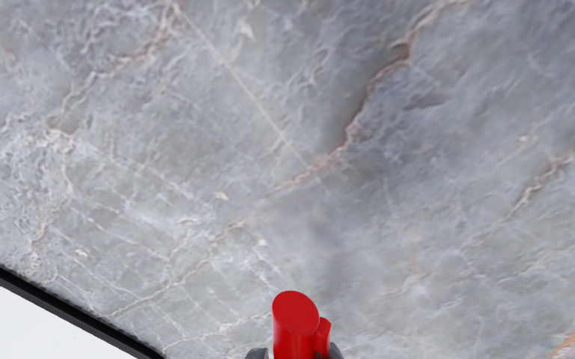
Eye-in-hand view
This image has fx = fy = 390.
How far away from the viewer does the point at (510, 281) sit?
0.141m.
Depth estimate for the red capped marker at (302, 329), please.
0.088m.
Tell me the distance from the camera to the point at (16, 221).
0.163m.
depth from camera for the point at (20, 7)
0.116m.
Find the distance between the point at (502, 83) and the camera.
0.107m.
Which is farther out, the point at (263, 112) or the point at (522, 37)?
The point at (263, 112).
